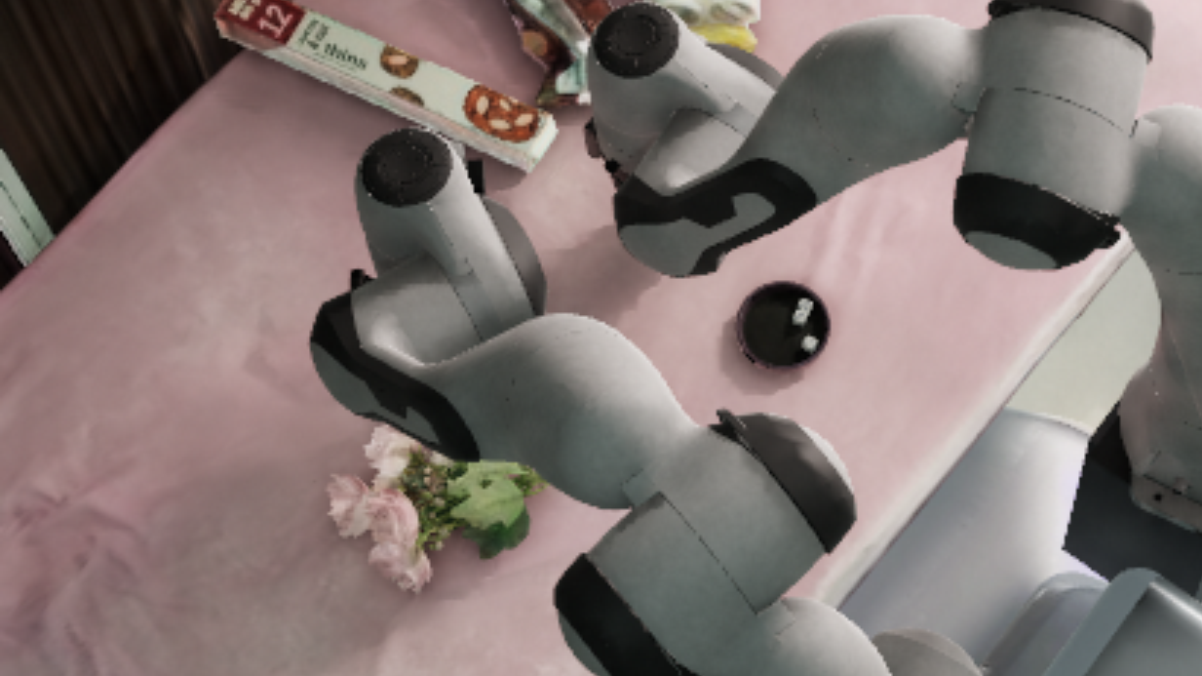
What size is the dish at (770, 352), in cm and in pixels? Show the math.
True size ≈ 8.2 cm
Edge pixels: (736, 327), (829, 327)
Size in the image = 829 − 736 = 93 px
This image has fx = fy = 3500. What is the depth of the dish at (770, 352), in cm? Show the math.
Depth = focal length × true size / size in the image = 3500 × 8.2 / 93 = 308.6 cm
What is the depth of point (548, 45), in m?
3.14
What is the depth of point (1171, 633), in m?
2.96
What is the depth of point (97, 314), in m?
3.06
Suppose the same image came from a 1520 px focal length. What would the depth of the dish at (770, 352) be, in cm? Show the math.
Depth = focal length × true size / size in the image = 1520 × 8.2 / 93 = 134.0 cm
